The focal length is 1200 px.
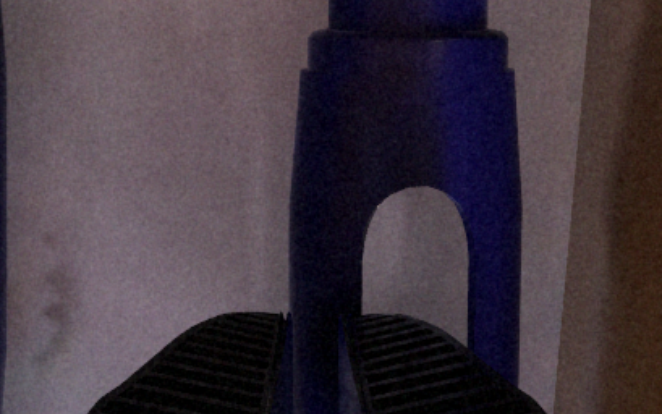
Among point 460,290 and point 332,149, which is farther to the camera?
point 460,290

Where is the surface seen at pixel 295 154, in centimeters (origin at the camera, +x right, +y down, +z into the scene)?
(-0.6, -0.8, 19.1)

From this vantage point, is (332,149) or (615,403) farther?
(615,403)

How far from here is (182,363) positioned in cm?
16.5

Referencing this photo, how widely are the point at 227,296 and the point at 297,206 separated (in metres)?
0.028

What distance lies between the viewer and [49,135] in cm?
19.9

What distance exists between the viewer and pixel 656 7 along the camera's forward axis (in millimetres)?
197

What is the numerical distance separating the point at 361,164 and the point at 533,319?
5.8cm

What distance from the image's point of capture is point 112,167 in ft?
0.661

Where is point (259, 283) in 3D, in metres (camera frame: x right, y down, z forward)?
(-0.012, 0.013, 0.210)

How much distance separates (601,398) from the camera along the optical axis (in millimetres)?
214

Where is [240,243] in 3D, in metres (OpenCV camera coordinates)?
(-0.016, 0.006, 0.208)

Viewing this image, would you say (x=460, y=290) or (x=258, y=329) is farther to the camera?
(x=460, y=290)

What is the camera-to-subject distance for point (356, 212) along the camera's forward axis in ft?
0.597

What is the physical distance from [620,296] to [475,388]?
60 millimetres

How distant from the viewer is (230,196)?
206mm

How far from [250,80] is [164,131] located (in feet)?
0.055

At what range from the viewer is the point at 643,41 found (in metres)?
0.201

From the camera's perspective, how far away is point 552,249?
21.8 centimetres

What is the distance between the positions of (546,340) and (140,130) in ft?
0.273

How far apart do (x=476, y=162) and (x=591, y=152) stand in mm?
47
